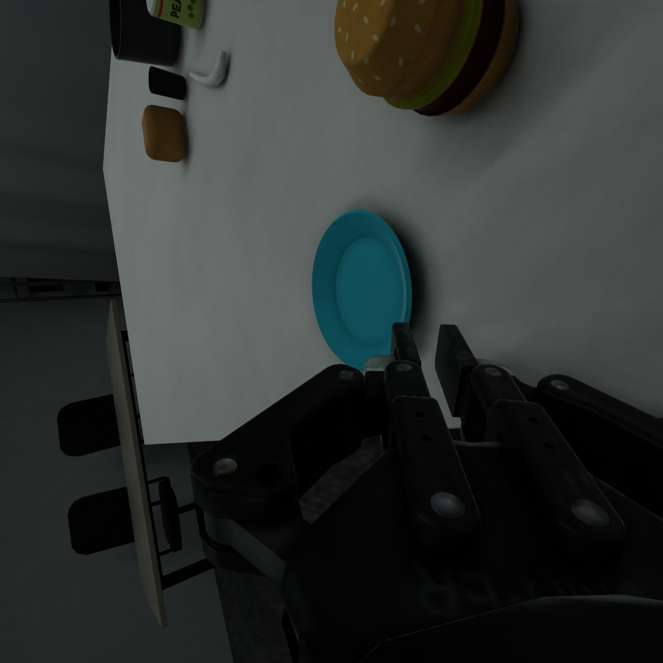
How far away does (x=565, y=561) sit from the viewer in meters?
0.070

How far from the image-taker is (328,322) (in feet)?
0.894

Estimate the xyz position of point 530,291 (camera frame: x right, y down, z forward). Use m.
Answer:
(0.081, -0.016, 0.162)

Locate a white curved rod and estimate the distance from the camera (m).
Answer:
(219, 68), 0.387 m

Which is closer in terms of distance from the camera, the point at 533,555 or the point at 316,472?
the point at 533,555

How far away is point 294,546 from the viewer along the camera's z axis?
7.4 cm

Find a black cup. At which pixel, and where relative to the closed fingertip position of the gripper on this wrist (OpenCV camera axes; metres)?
(166, 86), offset (-0.242, -0.307, 0.319)

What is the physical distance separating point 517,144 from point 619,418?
0.372 feet

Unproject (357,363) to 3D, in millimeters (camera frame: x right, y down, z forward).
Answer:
(16, 20, 245)

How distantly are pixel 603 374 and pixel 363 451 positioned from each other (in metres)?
1.588

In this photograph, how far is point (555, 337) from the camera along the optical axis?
6.15 inches

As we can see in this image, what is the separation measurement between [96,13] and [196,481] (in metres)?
2.002

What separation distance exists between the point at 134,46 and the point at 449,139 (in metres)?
0.493

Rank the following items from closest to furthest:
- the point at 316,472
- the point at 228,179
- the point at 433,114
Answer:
1. the point at 316,472
2. the point at 433,114
3. the point at 228,179

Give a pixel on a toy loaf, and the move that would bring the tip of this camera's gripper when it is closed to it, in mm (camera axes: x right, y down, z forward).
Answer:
(169,131), offset (-246, -260, 337)

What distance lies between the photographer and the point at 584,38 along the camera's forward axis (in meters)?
0.137

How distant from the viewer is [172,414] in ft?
2.639

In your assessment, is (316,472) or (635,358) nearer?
(316,472)

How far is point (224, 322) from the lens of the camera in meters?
0.483

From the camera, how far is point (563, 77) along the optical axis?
14.4 centimetres
